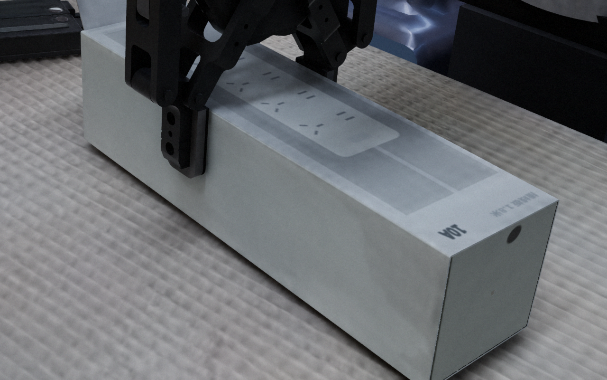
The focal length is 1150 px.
The depth at pixel (317, 265) is 50.8 centimetres.
The depth at pixel (251, 7) is 51.4 centimetres.
The depth at pixel (63, 41) is 72.7 centimetres.
The depth at pixel (227, 43) is 51.6 centimetres.
The depth at pixel (562, 372) is 50.6 centimetres.
The depth at pixel (389, 232) is 46.7 centimetres.
The distance of pixel (562, 372) from pixel (227, 43) is about 20.8 centimetres.
